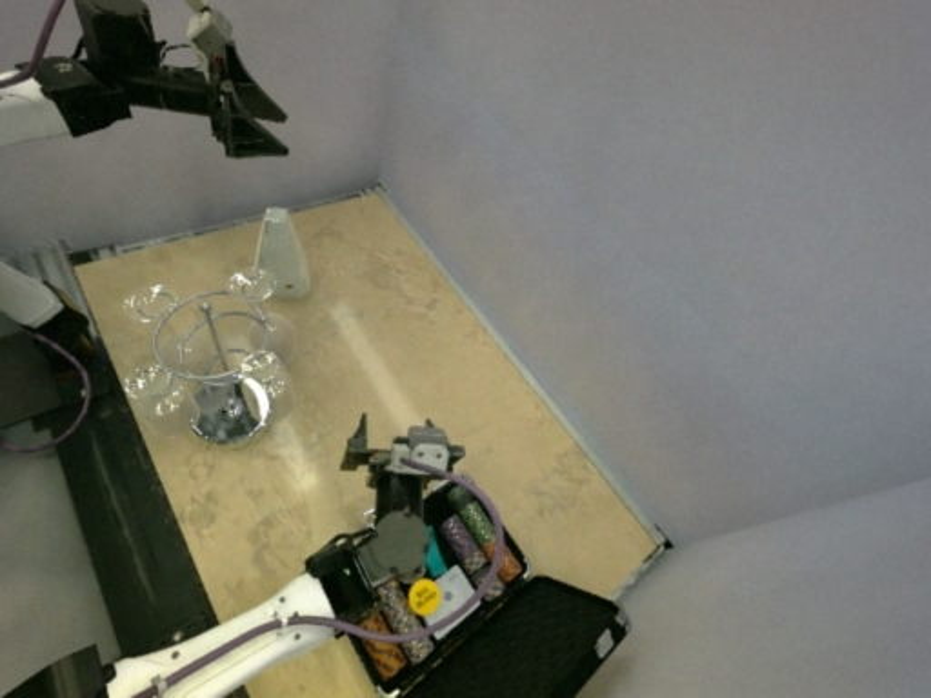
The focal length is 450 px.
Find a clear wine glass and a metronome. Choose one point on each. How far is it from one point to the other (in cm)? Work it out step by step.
Clear wine glass: pixel (266, 368), depth ≈ 63.6 cm
Metronome: pixel (290, 279), depth ≈ 94.9 cm
Gap across the image ≈ 19.7 cm
Depth gap = 94.9 - 63.6 = 31.3 cm
Total distance = √(gap across the image² + depth gap²) = √(19.7² + 31.3²) = 37.0 cm
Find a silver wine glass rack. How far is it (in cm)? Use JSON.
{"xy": [226, 400], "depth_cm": 78.8}
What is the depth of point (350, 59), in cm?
98.2
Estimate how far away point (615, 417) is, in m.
0.90
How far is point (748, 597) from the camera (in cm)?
56.3
